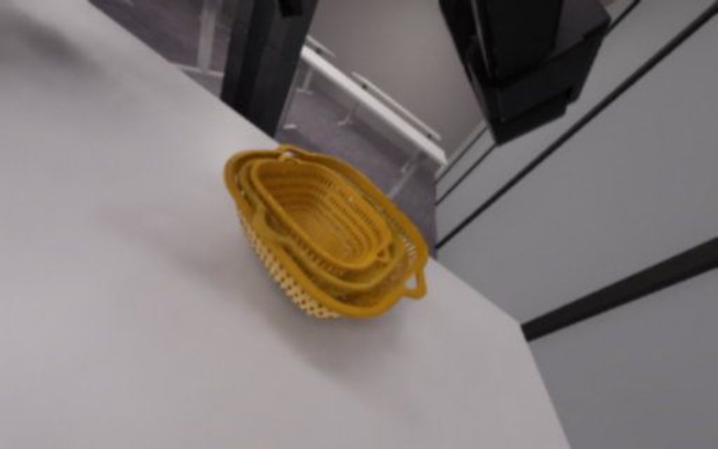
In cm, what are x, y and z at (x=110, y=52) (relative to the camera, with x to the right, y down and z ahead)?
(-38.1, -26.3, 32.0)

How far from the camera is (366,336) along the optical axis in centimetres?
21.9

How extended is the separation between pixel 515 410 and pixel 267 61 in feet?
2.560

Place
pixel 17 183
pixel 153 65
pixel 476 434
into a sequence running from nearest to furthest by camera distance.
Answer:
pixel 17 183 → pixel 476 434 → pixel 153 65

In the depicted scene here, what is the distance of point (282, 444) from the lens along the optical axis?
134 mm

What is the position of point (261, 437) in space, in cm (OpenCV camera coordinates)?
(-6.1, 13.3, 13.1)

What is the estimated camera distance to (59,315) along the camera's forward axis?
12.2cm

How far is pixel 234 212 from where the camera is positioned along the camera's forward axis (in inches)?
9.38

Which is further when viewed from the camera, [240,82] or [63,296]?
[240,82]

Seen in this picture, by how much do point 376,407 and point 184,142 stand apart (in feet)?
1.210

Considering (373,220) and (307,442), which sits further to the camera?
(373,220)

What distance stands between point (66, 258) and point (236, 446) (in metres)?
0.164

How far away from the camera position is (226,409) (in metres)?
0.131

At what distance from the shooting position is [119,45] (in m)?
0.348

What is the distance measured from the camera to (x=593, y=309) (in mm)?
743

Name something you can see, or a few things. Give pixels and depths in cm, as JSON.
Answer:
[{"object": "large yellow basket", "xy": [361, 312], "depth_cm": 14.0}, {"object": "small yellow basket", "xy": [275, 205], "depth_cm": 15.6}]

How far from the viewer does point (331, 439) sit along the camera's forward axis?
14.8 centimetres

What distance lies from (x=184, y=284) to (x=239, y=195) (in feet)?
0.280
